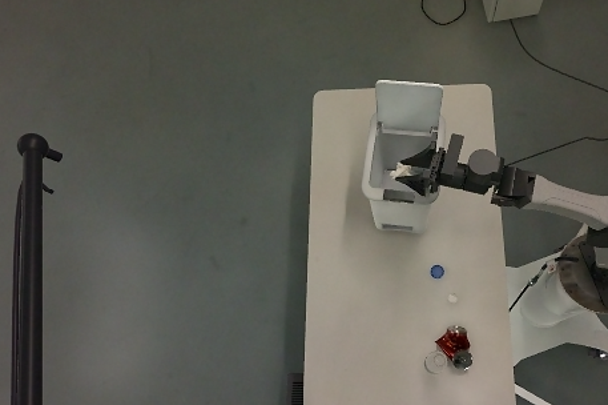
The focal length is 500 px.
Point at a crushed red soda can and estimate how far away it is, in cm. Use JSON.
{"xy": [451, 343], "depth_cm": 142.0}
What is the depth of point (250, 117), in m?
2.590
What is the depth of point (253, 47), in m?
2.711
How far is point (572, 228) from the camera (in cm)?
225.5
